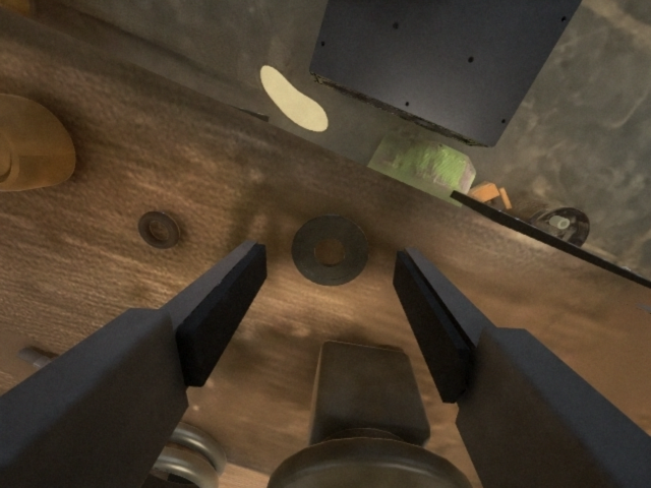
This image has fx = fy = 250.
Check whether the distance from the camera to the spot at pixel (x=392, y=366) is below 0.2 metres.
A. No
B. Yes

B

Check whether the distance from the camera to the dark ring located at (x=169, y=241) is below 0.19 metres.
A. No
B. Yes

B

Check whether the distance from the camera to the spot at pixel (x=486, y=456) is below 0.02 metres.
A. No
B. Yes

A

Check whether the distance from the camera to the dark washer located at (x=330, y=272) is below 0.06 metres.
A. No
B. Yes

A

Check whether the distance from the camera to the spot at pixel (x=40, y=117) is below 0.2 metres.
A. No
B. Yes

B

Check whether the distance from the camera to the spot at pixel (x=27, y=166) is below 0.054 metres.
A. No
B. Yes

A

